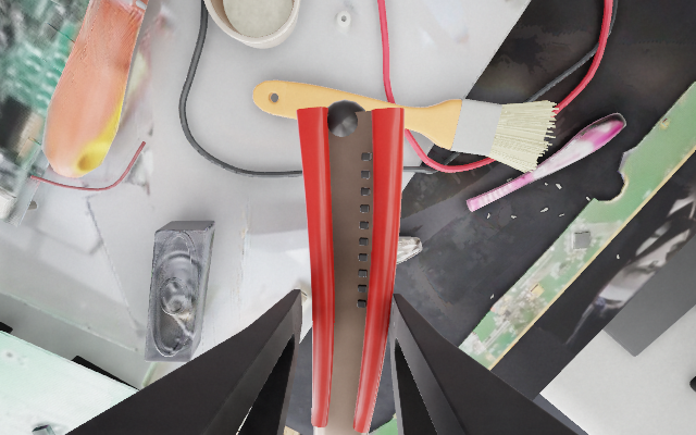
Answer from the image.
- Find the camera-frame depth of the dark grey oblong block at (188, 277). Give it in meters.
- I'd estimate 0.19 meters.
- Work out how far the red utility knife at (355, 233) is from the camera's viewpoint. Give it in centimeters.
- About 11 centimeters.
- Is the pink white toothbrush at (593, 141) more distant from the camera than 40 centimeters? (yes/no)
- no
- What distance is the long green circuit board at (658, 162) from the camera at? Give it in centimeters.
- Looks like 23 centimeters.
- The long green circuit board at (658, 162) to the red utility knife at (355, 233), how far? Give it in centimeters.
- 25 centimeters
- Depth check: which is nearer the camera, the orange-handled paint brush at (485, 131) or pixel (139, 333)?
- The orange-handled paint brush at (485, 131), by the look of it.
